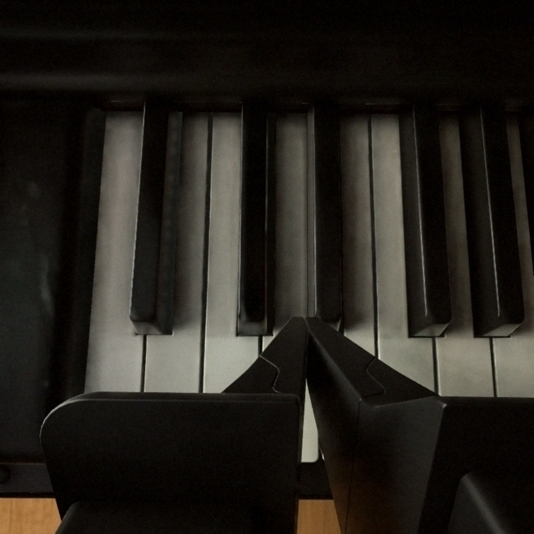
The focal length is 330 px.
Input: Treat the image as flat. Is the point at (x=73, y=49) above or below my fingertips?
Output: Above
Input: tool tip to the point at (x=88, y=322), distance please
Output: Approximately 3.7 inches
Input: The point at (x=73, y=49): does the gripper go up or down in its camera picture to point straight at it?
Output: Up
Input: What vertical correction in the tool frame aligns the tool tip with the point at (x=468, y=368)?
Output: Down: 1.0 inches
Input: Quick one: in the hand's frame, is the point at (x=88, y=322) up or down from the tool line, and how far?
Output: Down: 0.5 inches
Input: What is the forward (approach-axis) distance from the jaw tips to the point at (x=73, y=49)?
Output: Approximately 1.4 inches
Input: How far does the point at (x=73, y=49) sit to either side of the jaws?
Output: Left: 3.1 inches
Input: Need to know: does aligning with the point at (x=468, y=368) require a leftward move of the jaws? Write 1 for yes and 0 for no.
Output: 0
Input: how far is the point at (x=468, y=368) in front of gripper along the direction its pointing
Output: Approximately 0.7 inches
